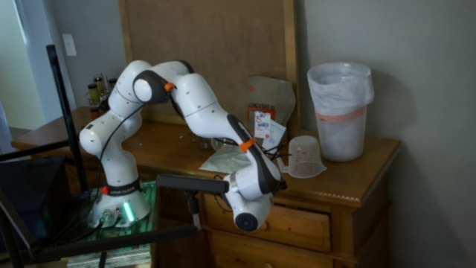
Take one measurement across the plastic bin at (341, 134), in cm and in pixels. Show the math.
Physical span ≈ 16.9 cm
Opposite edges: (319, 138), (364, 131)
Span in pixels = √((364 - 319)² + (138 - 131)²) = 46 px
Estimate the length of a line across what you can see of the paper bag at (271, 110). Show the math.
Physical span ≈ 18.9 cm
Opposite edges: (247, 110), (292, 111)
Span in pixels = √((292 - 247)² + (111 - 110)²) = 45 px
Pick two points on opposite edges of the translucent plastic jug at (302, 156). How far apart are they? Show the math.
Physical span ≈ 15.9 cm
Opposite edges: (278, 164), (319, 152)
Span in pixels = √((319 - 278)² + (164 - 152)²) = 43 px
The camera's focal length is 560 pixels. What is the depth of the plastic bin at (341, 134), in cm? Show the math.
Depth = focal length · physical span / span in pixels = 560 · 16.9 / 46 = 205.7 cm
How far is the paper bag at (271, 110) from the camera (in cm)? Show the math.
Depth = focal length · physical span / span in pixels = 560 · 18.9 / 45 = 235.2 cm
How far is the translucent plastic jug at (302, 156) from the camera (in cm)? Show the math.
Depth = focal length · physical span / span in pixels = 560 · 15.9 / 43 = 207.1 cm
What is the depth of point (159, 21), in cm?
253.6
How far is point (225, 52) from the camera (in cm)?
240.1
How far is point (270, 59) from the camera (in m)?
2.298
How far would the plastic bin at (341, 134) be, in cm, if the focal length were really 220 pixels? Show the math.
Depth = focal length · physical span / span in pixels = 220 · 16.9 / 46 = 80.8 cm
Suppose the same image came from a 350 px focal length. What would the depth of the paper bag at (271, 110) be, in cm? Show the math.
Depth = focal length · physical span / span in pixels = 350 · 18.9 / 45 = 147.0 cm
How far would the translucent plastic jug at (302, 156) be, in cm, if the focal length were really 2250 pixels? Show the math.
Depth = focal length · physical span / span in pixels = 2250 · 15.9 / 43 = 832.0 cm
